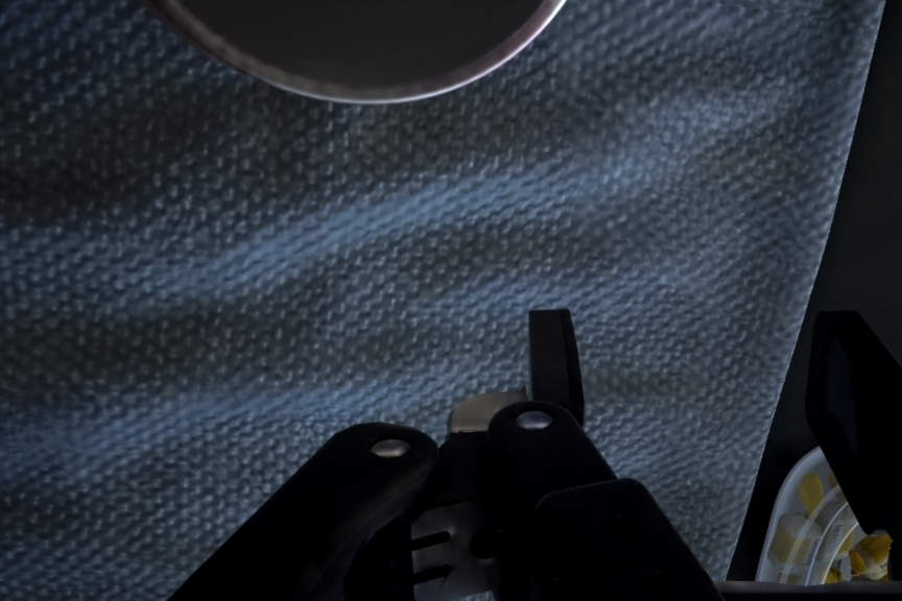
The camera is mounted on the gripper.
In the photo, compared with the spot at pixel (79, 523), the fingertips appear higher.
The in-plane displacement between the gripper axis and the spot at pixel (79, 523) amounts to 0.165 meters to the left and 0.104 meters down.
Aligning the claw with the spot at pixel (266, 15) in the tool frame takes 0.090 meters to the left and 0.048 meters up.
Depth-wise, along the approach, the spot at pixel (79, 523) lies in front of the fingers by 0.099 meters.
